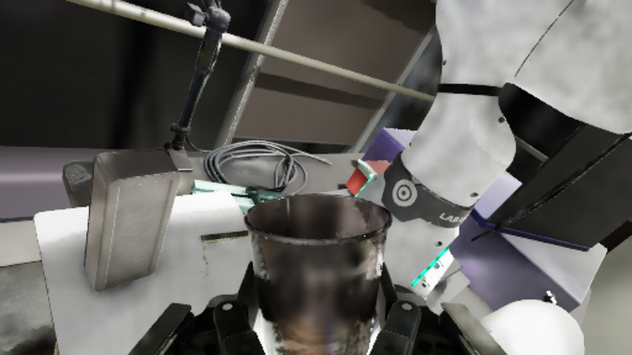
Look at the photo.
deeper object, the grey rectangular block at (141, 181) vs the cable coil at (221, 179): the cable coil
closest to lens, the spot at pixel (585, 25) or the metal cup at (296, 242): the metal cup at (296, 242)
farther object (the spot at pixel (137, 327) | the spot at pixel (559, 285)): the spot at pixel (559, 285)
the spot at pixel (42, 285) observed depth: 1.151 m
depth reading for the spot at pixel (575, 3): 0.299 m
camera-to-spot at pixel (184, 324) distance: 0.132 m
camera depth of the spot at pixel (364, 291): 0.149 m
